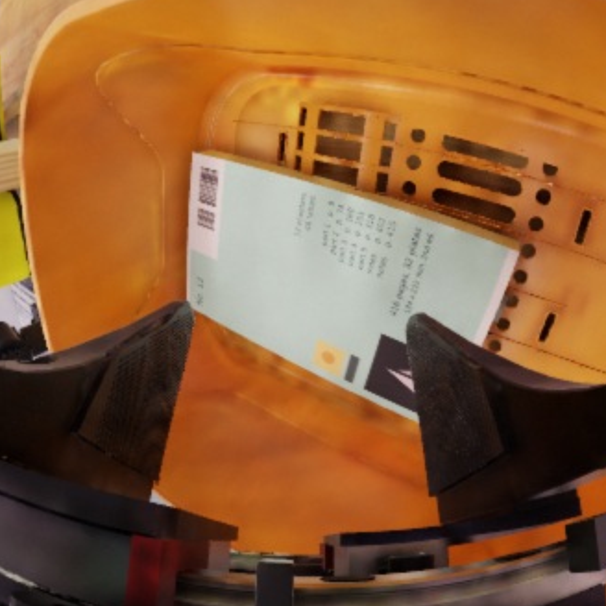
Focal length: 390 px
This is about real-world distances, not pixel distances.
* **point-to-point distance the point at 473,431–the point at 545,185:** 15.1 centimeters
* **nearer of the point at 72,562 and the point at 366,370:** the point at 72,562
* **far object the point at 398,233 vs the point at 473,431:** the point at 398,233
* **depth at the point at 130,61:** 17.2 centimeters
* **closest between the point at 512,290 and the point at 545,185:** the point at 545,185
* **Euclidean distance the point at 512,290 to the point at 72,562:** 22.8 centimeters
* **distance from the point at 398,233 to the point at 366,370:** 9.4 centimeters
